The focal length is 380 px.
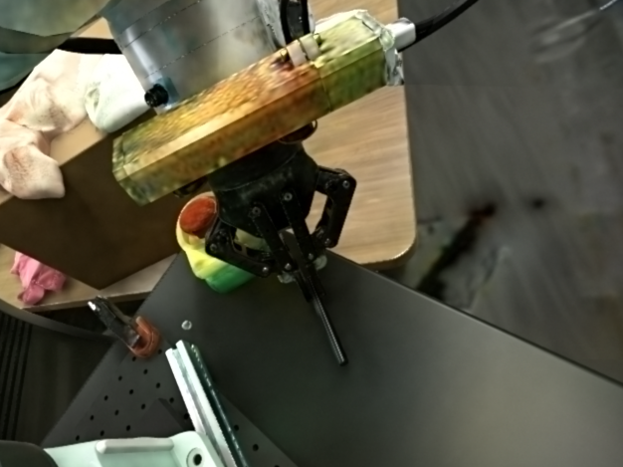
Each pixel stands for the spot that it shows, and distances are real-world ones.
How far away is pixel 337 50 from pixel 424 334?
219 millimetres

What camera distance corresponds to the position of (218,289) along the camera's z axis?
37.7cm

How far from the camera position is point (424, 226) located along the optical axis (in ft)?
4.568

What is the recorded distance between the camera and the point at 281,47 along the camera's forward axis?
0.835ft

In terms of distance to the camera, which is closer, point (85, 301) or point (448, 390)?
point (448, 390)

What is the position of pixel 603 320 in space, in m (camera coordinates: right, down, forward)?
(0.776, 0.247, 1.064)

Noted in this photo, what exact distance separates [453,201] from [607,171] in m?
0.431

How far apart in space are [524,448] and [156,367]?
325 mm

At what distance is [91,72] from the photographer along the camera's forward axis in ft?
1.885

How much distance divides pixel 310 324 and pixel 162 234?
0.438 m

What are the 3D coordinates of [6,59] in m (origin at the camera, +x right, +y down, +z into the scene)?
(-0.137, -0.076, 0.170)

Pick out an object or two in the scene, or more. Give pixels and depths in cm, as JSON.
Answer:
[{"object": "pen", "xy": [335, 349], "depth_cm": 30.1}]

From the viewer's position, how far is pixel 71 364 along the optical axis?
0.781 meters

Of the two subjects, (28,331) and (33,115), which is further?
(28,331)

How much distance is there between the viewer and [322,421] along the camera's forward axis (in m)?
0.294

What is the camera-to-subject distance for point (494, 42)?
5.670ft

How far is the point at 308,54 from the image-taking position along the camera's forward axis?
183 millimetres

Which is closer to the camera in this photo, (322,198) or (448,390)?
(448,390)
